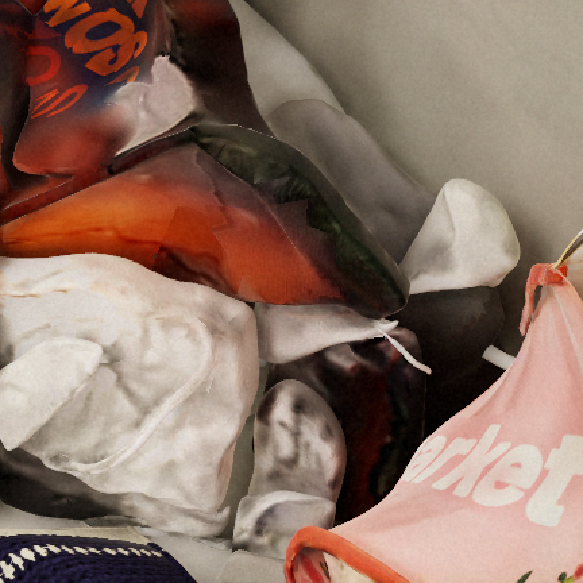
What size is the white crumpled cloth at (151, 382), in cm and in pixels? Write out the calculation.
Physical span ≈ 13.9 cm
Opposite edges: (0, 351), (252, 404)
Apparent span = sqrt((252 - 0)^2 + (404 - 351)^2) = 258 px
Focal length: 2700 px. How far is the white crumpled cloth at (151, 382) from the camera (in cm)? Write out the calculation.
Distance = focal length * physical span / apparent span = 2700 * 13.9 / 258 = 145.5 cm
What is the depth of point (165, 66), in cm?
143.5
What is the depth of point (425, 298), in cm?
152.6
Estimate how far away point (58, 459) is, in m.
1.463
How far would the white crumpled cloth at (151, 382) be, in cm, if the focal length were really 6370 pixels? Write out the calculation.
Distance = focal length * physical span / apparent span = 6370 * 13.9 / 258 = 343.2 cm
